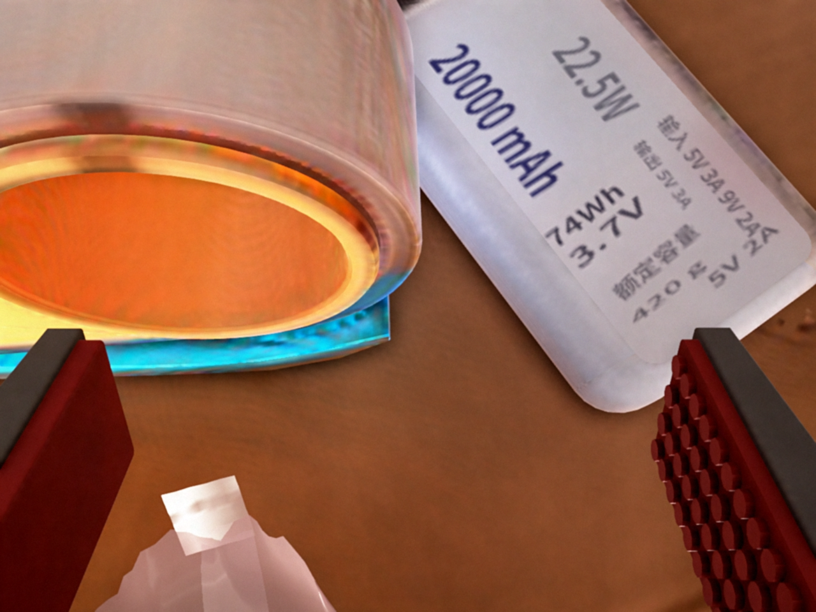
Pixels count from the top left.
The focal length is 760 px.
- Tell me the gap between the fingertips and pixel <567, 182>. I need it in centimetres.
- About 8.3 centimetres.
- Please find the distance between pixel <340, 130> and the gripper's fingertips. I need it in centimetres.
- About 3.6 centimetres.
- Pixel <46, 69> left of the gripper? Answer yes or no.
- Yes.
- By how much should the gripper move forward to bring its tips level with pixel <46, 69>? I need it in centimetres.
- About 1.5 centimetres.
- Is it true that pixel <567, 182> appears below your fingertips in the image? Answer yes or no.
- No.
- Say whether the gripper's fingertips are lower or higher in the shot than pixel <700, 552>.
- Higher.
